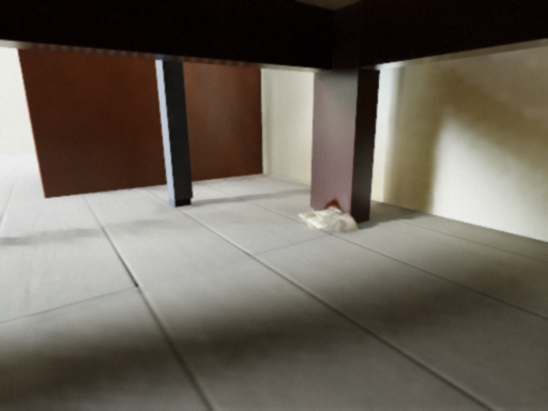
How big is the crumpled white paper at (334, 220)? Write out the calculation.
True span: about 9.4 cm
Endpoints: (303, 220), (355, 220)
Span in the image = 355 - 303 = 52 px
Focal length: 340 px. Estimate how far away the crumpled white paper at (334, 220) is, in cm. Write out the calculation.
Distance = focal length * true span / span in the image = 340 * 9.4 / 52 = 61.5 cm
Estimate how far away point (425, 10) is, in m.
0.437
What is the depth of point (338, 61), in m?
0.567
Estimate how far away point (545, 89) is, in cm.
49.4
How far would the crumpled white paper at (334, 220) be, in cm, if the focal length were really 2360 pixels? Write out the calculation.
Distance = focal length * true span / span in the image = 2360 * 9.4 / 52 = 426.6 cm
